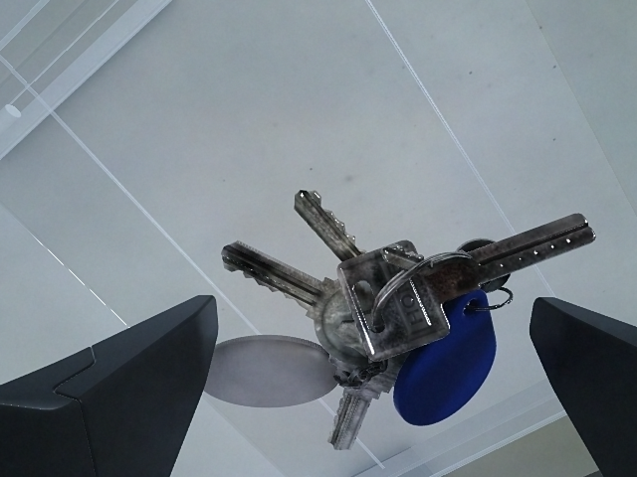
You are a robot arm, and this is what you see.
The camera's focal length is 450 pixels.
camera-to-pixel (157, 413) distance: 8 cm
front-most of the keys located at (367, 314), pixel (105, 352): pixel (105, 352)
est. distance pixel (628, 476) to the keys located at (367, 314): 6 cm
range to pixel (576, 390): 9 cm
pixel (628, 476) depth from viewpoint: 8 cm
